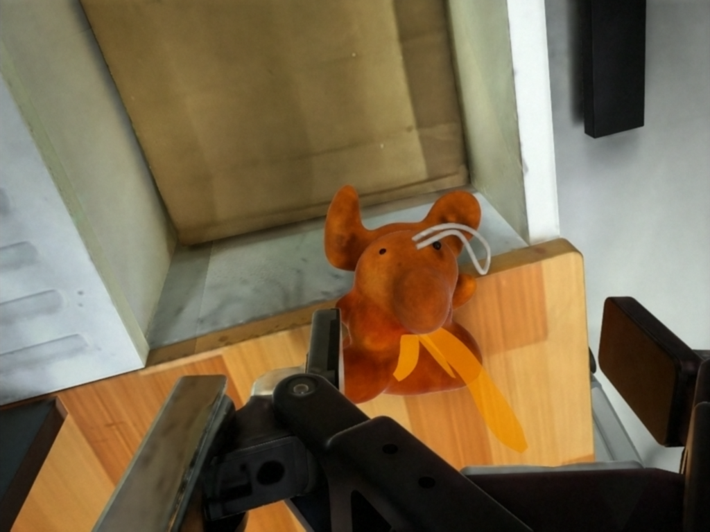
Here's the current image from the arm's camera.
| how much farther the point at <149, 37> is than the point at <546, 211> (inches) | 1.4 |
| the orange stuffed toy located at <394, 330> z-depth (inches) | 7.5 |
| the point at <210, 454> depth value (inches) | 4.0 |
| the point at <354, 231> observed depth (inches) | 8.3 |
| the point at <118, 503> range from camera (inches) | 3.3 |
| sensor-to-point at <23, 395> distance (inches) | 8.4 |
